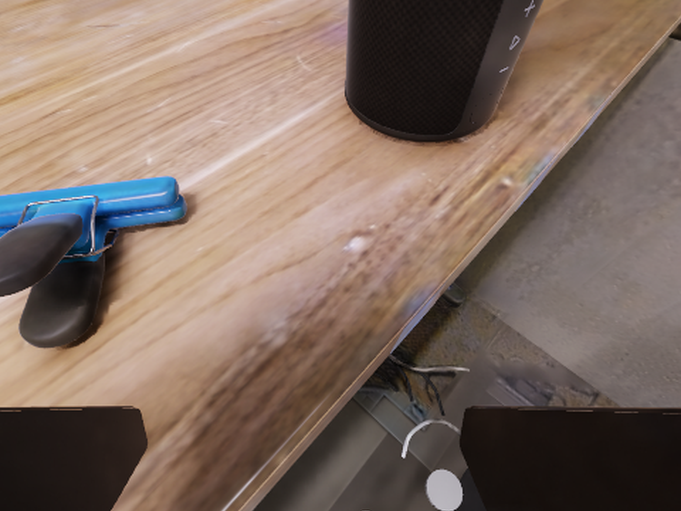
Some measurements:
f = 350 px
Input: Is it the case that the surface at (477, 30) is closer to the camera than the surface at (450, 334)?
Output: yes
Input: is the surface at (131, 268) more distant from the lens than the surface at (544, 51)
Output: no
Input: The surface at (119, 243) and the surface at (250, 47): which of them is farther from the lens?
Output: the surface at (250, 47)
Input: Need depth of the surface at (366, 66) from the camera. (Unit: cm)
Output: 16 centimetres
